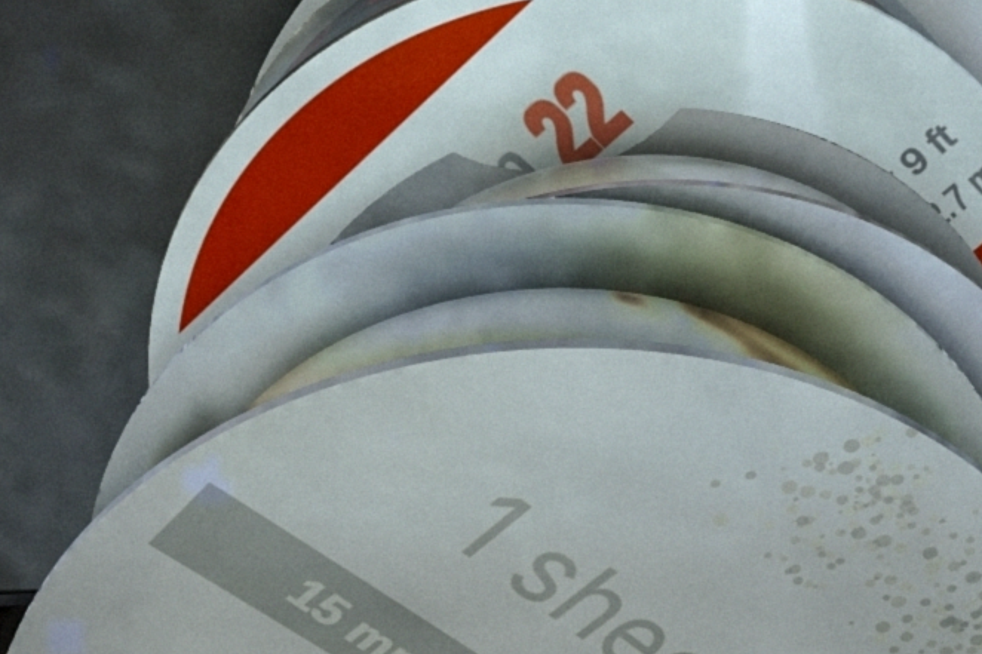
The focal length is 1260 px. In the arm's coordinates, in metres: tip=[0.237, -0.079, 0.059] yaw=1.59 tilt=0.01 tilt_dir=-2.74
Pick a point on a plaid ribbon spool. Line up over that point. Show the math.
Plaid ribbon spool: pixel (604, 43)
Going straight down, the gripper lands at: (556, 313)
Gap right in the image ~ 0.004 m
Gap up in the image ~ 0.044 m
Image right, in the arm's axes = (cos(yaw), sin(yaw)) = (cos(1.59), sin(1.59)) = (-0.019, 1.000)
Image up, in the arm's axes = (-sin(yaw), cos(yaw)) = (-1.000, -0.019)
Move = gap right * image right + gap up * image up = 0.004 * (-0.019, 1.000) + 0.044 * (-1.000, -0.019) = (-0.044, 0.003) m
New position = tip + move = (0.237, -0.079) + (-0.044, 0.003) = (0.193, -0.076) m
Length of the move = sqrt((-0.044)**2 + 0.003**2) = 0.044 m
Lined up already (within 0.02 m)? 0.044 >= 0.02, so no
